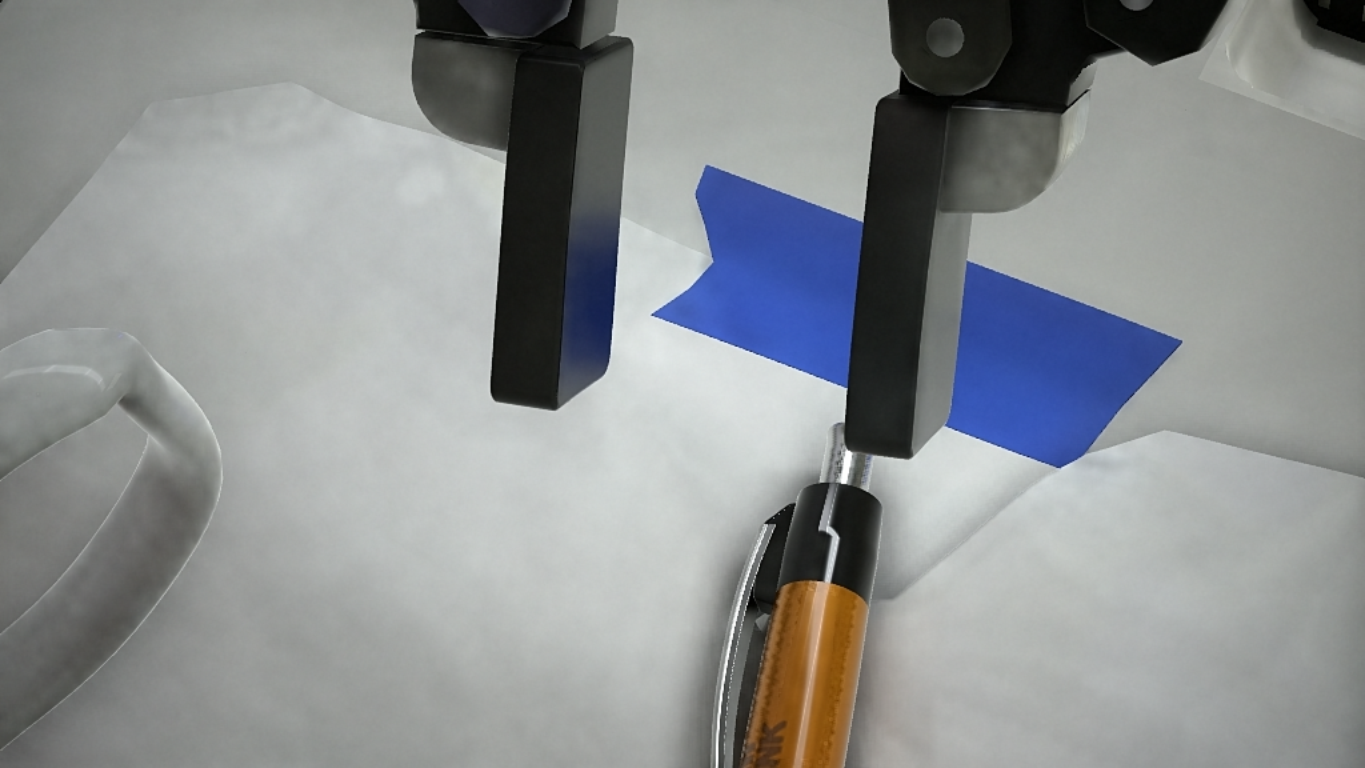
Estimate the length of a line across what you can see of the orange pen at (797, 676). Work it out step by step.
Actual span ≈ 1.2 cm
Edge pixels: (758, 670), (857, 687)
Span in the image = √((857 − 758)² + (687 − 670)²) = 100 px
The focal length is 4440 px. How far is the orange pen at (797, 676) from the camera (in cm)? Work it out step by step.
Depth = focal length × actual span / span in the image = 4440 × 1.2 / 100 = 53.3 cm
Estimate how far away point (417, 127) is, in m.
0.59
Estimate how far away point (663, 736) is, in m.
0.54
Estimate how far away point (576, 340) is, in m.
0.46
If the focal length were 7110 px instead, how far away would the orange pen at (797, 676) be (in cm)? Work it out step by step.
Depth = focal length × actual span / span in the image = 7110 × 1.2 / 100 = 85.3 cm
